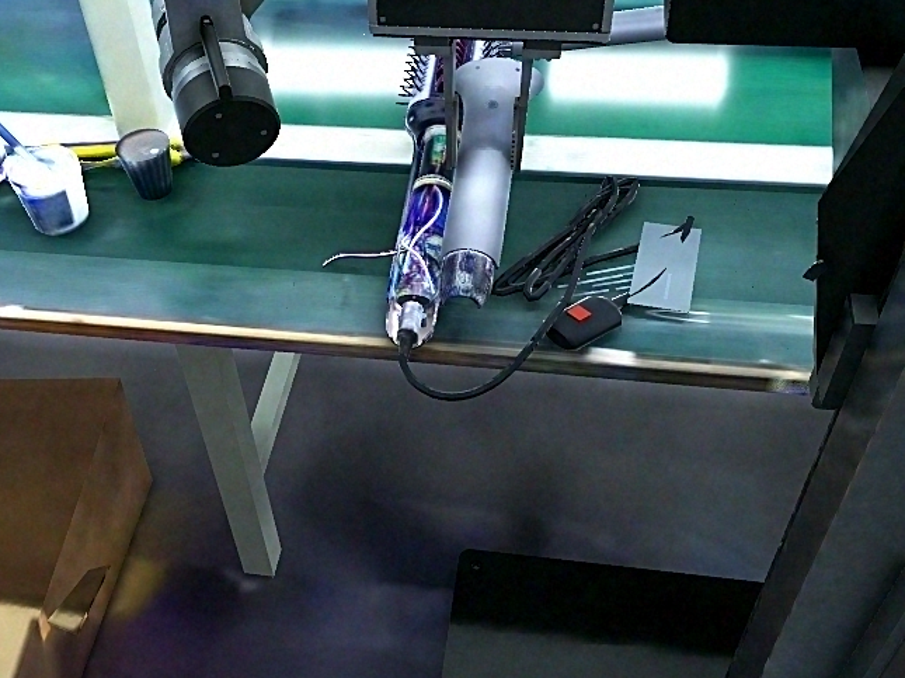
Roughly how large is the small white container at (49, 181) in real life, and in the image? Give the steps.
Real span ≈ 7.5 cm
Edges: (33, 147), (62, 234)
Span in the image = √((62 - 33)² + (234 - 147)²) = 92 px
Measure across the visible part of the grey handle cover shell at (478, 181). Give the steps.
Real span ≈ 4.2 cm
Edges: (453, 179), (510, 185)
Span in the image = √((510 - 453)² + (185 - 179)²) = 57 px
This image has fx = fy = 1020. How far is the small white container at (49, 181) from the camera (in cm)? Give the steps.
Depth = focal length · real span / span in the image = 1020 · 7.5 / 92 = 83.2 cm
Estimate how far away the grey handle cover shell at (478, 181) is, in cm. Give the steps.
Depth = focal length · real span / span in the image = 1020 · 4.2 / 57 = 75.2 cm
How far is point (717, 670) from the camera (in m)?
0.984
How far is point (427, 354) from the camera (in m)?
0.756
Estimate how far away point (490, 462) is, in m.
1.575
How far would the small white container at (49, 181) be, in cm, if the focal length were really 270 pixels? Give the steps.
Depth = focal length · real span / span in the image = 270 · 7.5 / 92 = 22.0 cm
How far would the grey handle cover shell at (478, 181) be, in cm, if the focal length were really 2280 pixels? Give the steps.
Depth = focal length · real span / span in the image = 2280 · 4.2 / 57 = 168.0 cm
